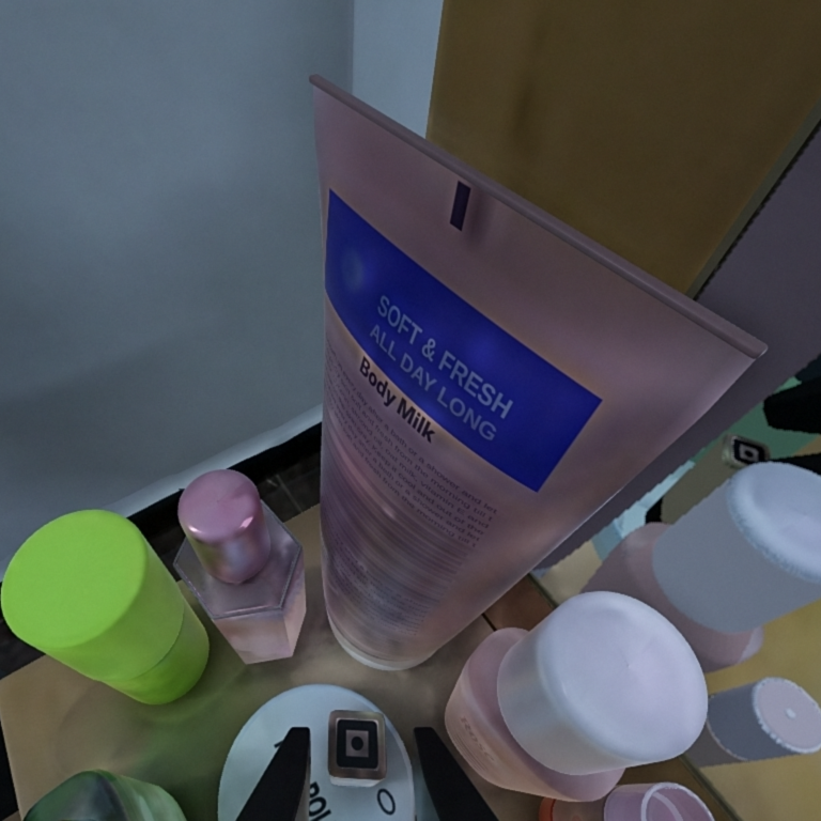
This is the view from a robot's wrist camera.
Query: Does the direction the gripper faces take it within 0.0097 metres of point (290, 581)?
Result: no
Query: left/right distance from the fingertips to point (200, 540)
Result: 0.036 metres left
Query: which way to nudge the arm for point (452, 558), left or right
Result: right
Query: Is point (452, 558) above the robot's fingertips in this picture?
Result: yes
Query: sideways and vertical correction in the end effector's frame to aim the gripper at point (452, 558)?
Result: 0.018 metres right, 0.040 metres up
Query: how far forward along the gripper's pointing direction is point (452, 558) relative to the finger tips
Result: about 0.007 metres
